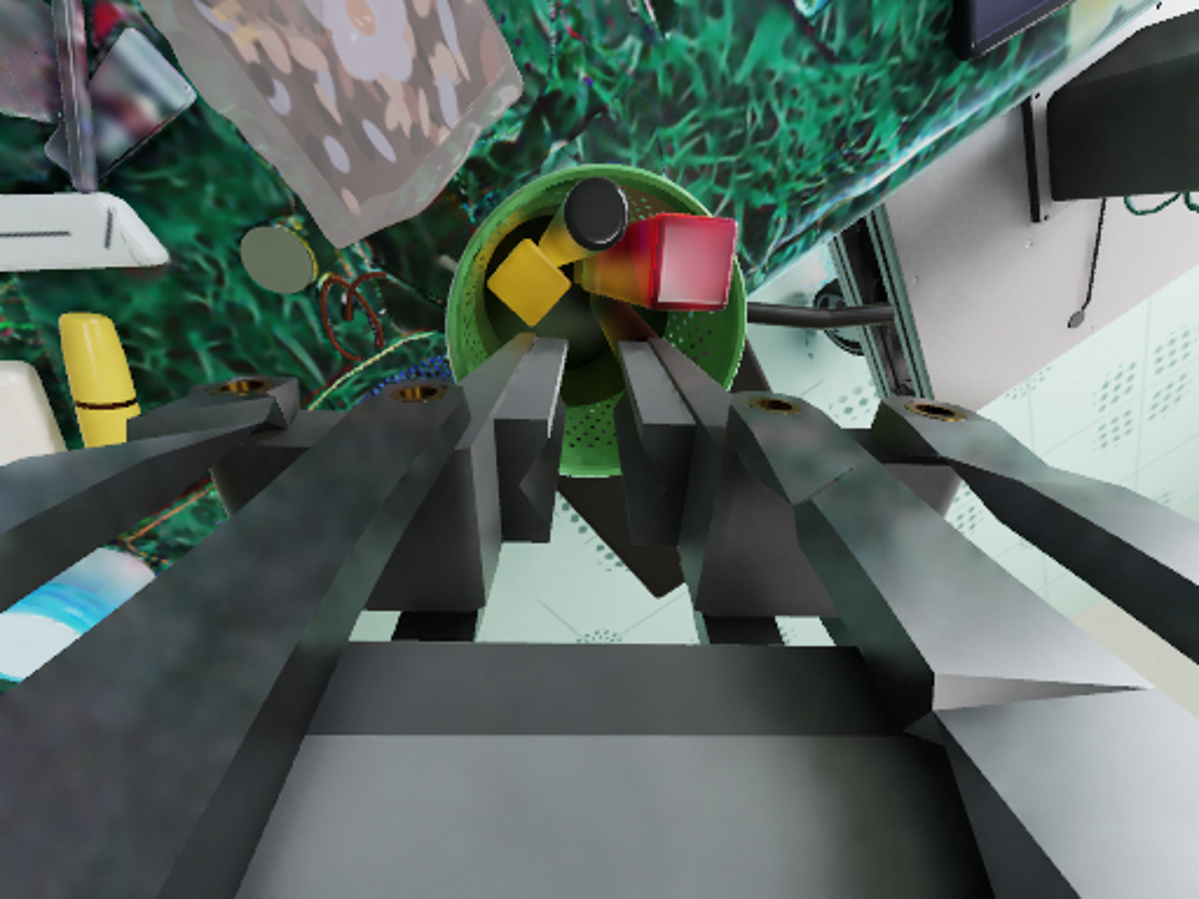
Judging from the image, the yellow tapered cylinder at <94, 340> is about 1.5 inches long.
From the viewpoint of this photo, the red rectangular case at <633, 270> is 4.0 inches away.
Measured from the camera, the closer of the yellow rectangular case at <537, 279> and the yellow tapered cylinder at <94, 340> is the yellow rectangular case.
